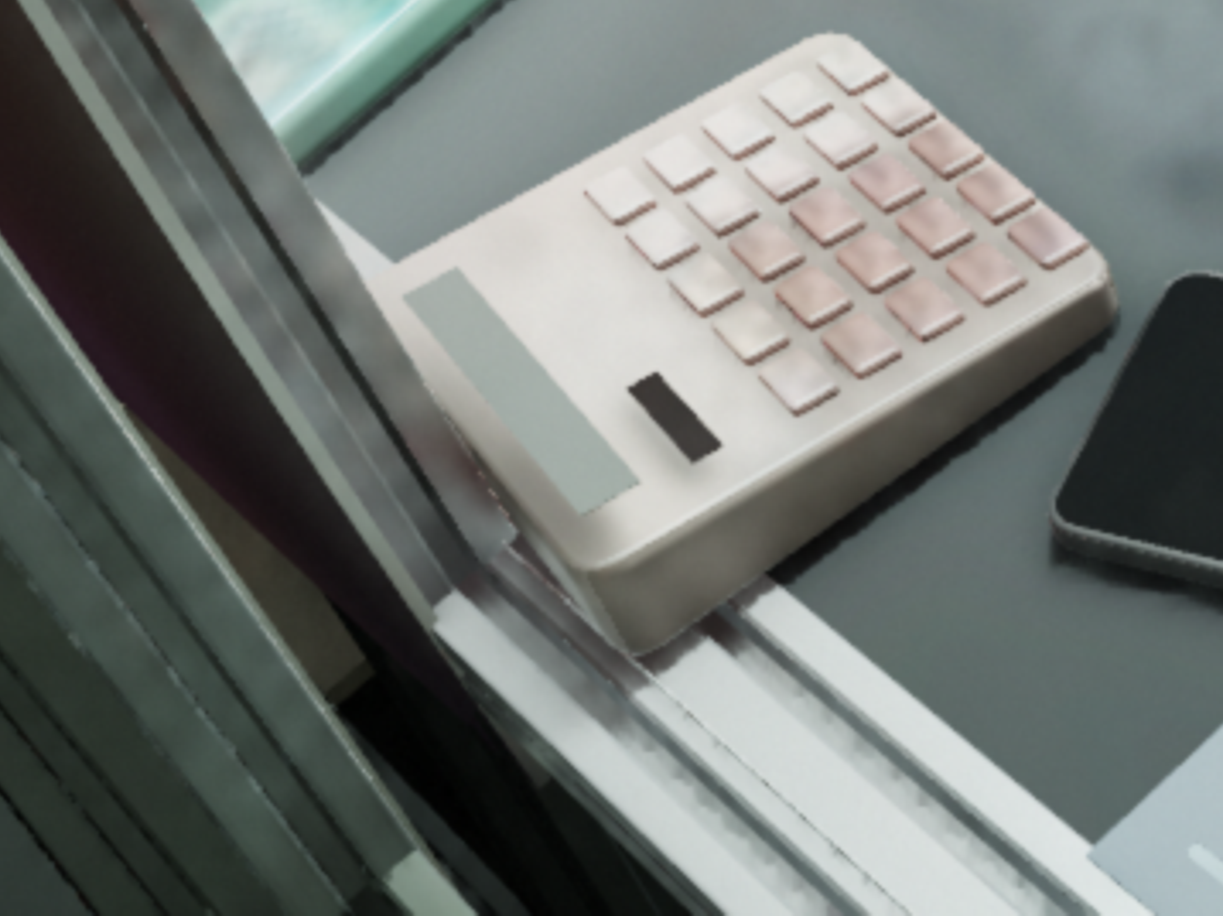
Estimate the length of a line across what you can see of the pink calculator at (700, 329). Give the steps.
Actual size: about 13.9 cm
Endpoints: (488, 482), (969, 137)
Size in the image = sqrt((969 - 488)^2 + (482 - 137)^2) = 592 px
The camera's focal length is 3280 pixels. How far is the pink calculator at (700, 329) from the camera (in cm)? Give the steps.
Distance from the camera = focal length * actual size / size in the image = 3280 * 13.9 / 592 = 77.0 cm
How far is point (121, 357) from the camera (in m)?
0.84
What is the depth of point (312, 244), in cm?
67.4
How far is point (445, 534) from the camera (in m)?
0.74
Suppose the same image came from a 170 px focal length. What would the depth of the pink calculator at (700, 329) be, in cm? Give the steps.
Distance from the camera = focal length * actual size / size in the image = 170 * 13.9 / 592 = 4.0 cm
